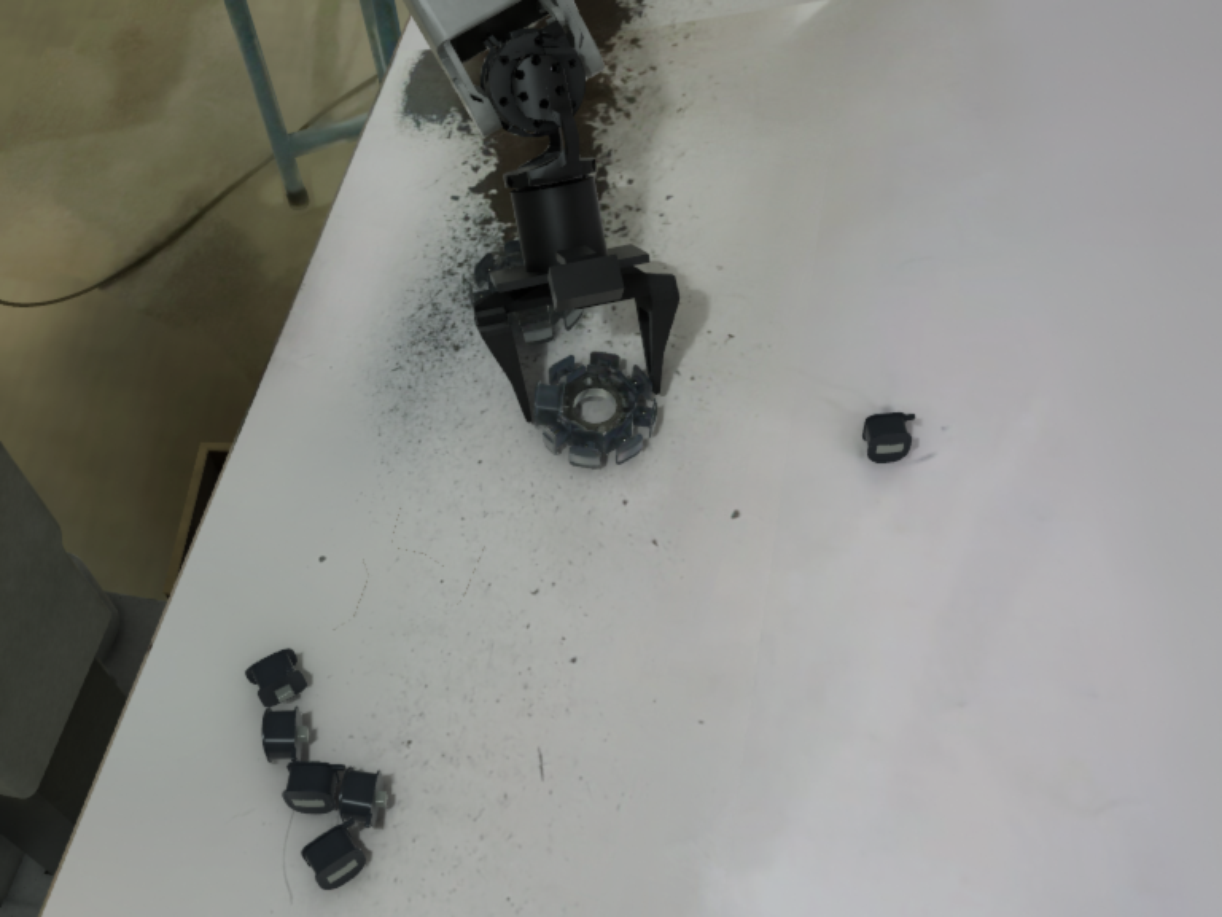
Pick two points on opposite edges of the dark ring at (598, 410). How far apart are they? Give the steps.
Physical size ≈ 8.5 cm
Edges: (533, 410), (657, 410)
Apparent size = 657 - 533 = 124 px
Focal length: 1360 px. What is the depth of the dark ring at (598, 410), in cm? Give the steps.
Distance = focal length · physical size / apparent size = 1360 · 8.5 / 124 = 93.2 cm
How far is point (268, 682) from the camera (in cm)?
82.2
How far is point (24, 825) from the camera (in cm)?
120.4
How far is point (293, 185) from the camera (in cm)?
214.0
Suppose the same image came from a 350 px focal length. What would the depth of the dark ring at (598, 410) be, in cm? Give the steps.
Distance = focal length · physical size / apparent size = 350 · 8.5 / 124 = 24.0 cm
